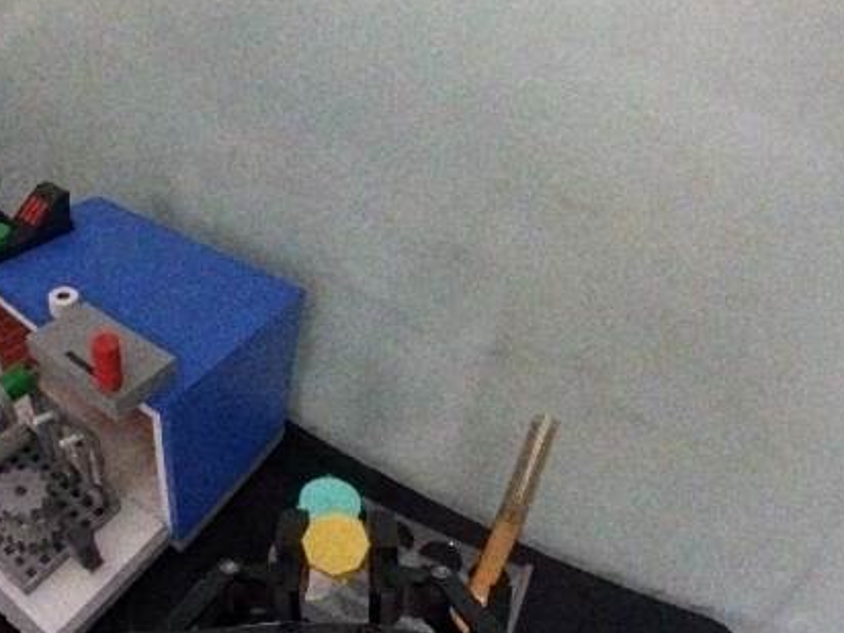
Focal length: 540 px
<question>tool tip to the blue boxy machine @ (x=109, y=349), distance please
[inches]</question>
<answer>5.8 in</answer>
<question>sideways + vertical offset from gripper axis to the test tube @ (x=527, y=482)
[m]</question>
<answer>right 0.100 m, down 0.063 m</answer>
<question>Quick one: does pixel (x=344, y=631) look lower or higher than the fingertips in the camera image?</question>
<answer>lower</answer>
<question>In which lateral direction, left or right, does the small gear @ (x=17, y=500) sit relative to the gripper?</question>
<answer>left</answer>
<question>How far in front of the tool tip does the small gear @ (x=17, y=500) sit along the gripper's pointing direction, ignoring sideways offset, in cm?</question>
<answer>11.2 cm</answer>
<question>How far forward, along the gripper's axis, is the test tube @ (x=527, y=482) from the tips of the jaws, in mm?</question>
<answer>127 mm</answer>
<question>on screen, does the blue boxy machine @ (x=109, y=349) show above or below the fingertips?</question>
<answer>above</answer>
